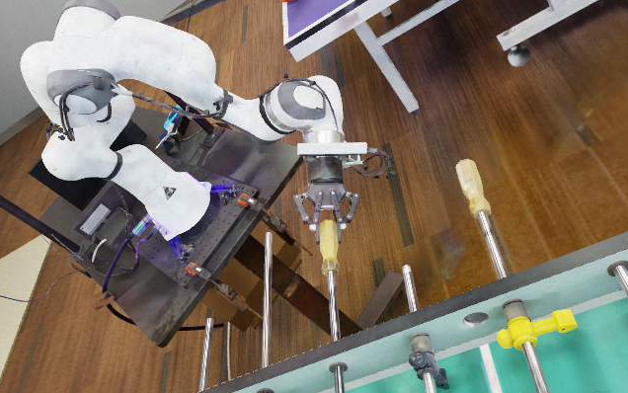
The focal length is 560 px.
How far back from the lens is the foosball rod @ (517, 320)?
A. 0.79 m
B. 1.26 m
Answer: A
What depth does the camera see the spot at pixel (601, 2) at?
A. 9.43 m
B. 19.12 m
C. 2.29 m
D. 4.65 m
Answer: C
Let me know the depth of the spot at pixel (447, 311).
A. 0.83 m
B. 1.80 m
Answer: A
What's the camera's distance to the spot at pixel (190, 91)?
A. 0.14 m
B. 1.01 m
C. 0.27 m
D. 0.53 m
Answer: B
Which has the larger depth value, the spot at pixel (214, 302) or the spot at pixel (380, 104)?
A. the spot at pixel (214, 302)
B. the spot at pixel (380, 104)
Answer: B
